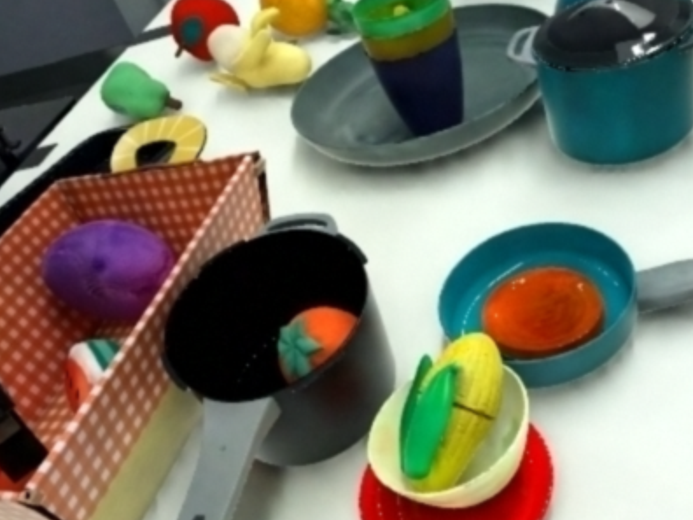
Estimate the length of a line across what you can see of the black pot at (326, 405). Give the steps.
Physical size ≈ 12.1 cm
Edge pixels: (182, 291), (315, 463)
Apparent size = √((315 - 182)² + (463 - 291)²) = 217 px
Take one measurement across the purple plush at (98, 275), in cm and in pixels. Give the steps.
Physical size ≈ 7.0 cm
Edge pixels: (76, 309), (133, 224)
Apparent size = √((133 - 76)² + (309 - 224)²) = 102 px
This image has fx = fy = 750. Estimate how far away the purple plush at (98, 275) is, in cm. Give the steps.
Distance = focal length × physical size / apparent size = 750 × 7.0 / 102 = 51.5 cm
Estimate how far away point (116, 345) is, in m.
0.489
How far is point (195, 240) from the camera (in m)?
0.438
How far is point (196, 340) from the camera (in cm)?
42.9
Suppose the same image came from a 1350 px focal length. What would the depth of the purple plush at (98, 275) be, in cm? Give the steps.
Distance = focal length × physical size / apparent size = 1350 × 7.0 / 102 = 92.6 cm
